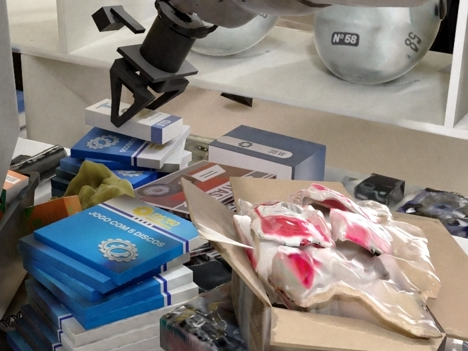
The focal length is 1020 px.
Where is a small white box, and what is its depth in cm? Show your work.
Pixel: (100, 118)
Edge pixels: (84, 109), (181, 133)
Size in the image = √((181 - 84)² + (133 - 109)²) = 100 px
Physical size ≈ 13.4 cm
Depth = focal length · physical size / size in the image = 1020 · 13.4 / 100 = 136.7 cm
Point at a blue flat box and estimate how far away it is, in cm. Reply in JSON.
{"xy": [86, 236], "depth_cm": 101.5}
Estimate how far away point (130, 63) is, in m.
1.27
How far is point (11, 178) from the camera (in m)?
1.16
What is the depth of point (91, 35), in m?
2.16
